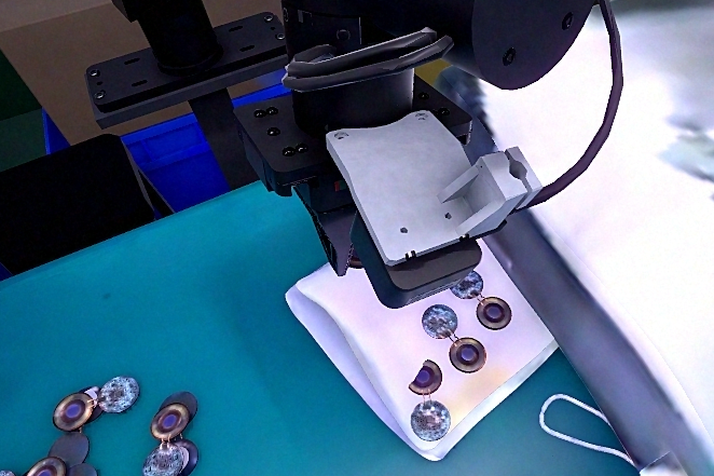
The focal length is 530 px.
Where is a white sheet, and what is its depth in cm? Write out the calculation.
Pixel: (354, 309)
Edges: (351, 385), (500, 264)
Span in the image = √((500 − 351)² + (385 − 264)²) = 192 px
Actual span ≈ 13.7 cm
Depth = focal length × actual span ÷ span in the image = 530 × 13.7 ÷ 192 = 37.8 cm
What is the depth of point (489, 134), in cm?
37.3
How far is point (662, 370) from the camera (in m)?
0.272
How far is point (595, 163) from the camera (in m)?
0.351
